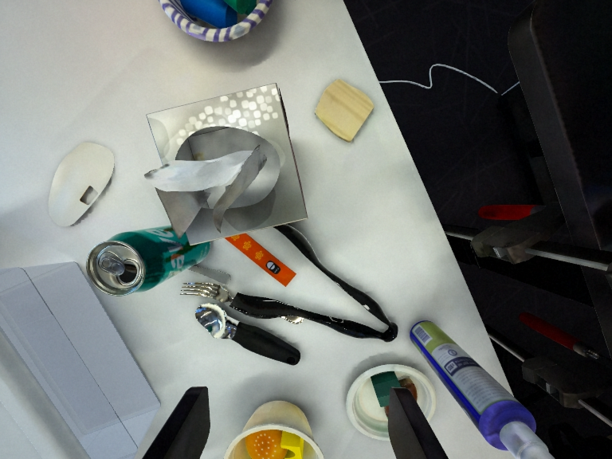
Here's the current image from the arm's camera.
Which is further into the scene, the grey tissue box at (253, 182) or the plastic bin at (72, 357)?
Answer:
the plastic bin
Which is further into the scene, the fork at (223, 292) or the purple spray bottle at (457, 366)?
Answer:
the fork
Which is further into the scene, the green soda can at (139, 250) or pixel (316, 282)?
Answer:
pixel (316, 282)
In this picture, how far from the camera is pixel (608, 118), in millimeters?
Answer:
140 mm
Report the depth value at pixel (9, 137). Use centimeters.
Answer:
28.0 cm
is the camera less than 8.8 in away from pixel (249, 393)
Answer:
no
